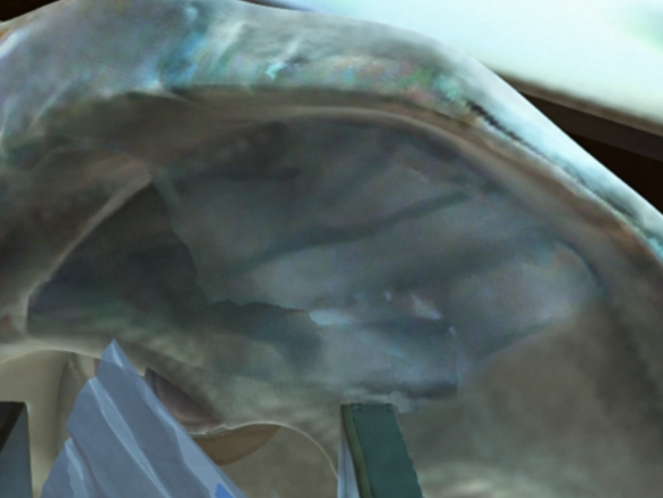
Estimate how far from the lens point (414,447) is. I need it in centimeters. 32.0cm
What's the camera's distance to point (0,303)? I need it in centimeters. 30.6cm
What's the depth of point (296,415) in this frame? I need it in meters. 0.328m
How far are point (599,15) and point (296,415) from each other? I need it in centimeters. 33.1cm
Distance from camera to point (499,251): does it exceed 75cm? no
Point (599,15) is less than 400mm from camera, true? no
